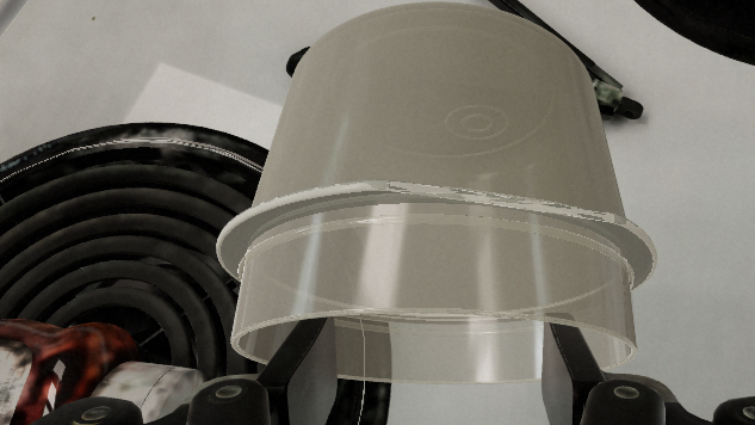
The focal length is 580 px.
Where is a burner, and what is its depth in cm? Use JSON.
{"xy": [17, 269], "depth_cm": 26.2}
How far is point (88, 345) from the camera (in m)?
0.213
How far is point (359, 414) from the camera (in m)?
0.250
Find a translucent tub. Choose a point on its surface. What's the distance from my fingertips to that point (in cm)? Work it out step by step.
Where the fingertips would meet: pixel (438, 345), depth ≈ 14.2 cm
Translucent tub: pixel (432, 247), depth ≈ 9.1 cm
Ahead = object depth − fingertip depth = 9.1 − 14.2 = -5.1 cm
Right of the fingertips ≈ 0.1 cm
Down from the fingertips ≈ -2.9 cm
Straight-line distance = √(ahead² + right² + down²) = √((-5.1)² + 0.1² + (-2.9)²) = 5.9 cm
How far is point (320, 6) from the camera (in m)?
0.318
